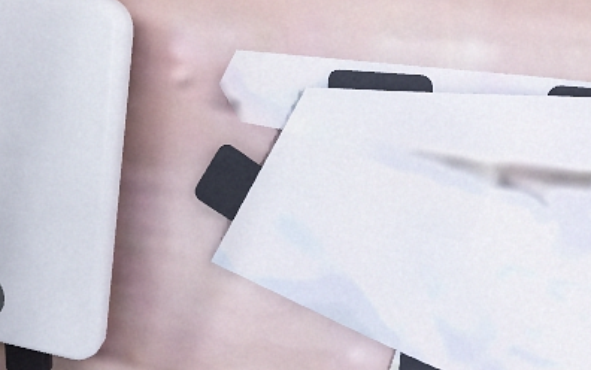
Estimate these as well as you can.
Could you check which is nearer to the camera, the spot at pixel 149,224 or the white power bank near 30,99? white power bank near 30,99
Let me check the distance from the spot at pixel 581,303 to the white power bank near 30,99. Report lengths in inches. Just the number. 9.2
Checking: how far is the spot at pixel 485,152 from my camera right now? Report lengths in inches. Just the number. 8.4
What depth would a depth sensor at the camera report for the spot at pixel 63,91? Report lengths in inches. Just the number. 8.0
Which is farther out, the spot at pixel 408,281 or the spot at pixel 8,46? spot at pixel 408,281
